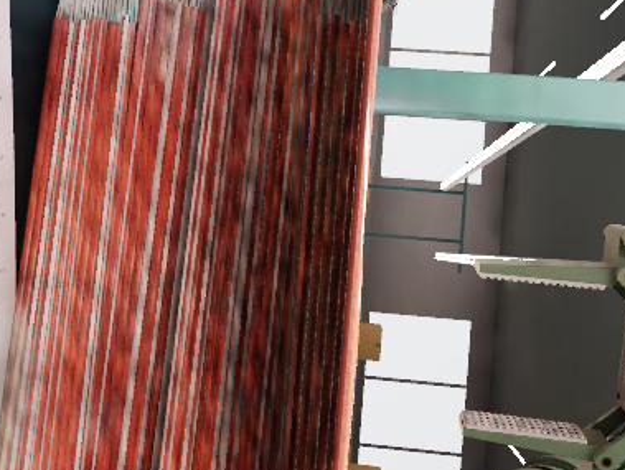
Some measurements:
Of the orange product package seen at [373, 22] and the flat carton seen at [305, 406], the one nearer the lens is the orange product package.
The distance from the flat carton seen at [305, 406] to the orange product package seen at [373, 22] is 15.1 cm.
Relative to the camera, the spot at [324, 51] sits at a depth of 22.7 cm.
